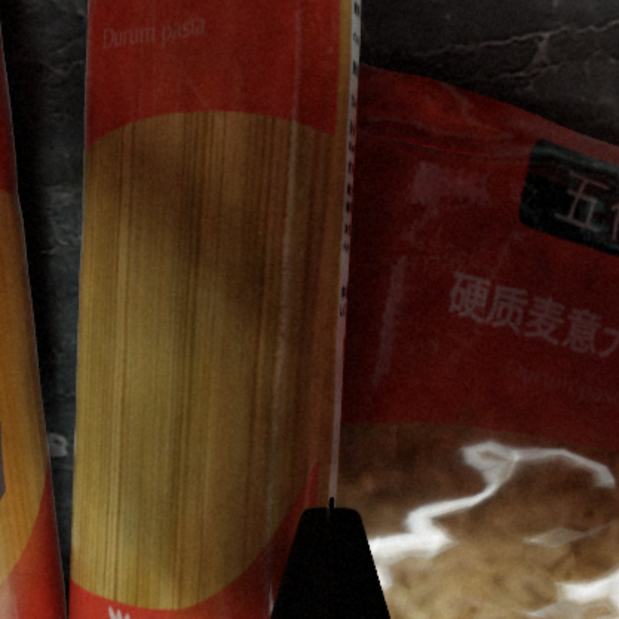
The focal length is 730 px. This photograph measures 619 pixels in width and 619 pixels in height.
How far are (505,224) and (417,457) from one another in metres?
0.06

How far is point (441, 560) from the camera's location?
0.18 m

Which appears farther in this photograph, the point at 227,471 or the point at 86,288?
the point at 86,288

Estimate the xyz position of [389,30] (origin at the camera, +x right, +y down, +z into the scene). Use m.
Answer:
(0.023, -0.080, 0.202)

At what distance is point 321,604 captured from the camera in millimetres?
95

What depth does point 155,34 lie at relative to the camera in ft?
0.52

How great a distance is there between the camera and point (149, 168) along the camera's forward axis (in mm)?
163

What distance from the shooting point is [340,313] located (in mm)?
149

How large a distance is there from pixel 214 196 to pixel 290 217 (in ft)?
0.06

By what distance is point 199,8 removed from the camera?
0.498 ft

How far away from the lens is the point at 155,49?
160 mm

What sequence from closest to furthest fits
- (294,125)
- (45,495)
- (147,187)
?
(294,125) < (147,187) < (45,495)

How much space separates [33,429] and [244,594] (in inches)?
2.78

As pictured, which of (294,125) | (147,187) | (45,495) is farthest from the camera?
(45,495)

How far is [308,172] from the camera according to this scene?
142mm

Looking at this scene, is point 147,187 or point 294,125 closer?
point 294,125

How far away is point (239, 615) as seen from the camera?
0.15m

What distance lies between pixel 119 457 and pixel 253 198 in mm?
71

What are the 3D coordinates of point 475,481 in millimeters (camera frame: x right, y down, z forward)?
(40, 41, 178)

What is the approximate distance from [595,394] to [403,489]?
0.169 ft

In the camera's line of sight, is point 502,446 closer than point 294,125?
No

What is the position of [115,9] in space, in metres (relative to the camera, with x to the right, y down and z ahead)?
(-0.046, -0.070, 0.167)
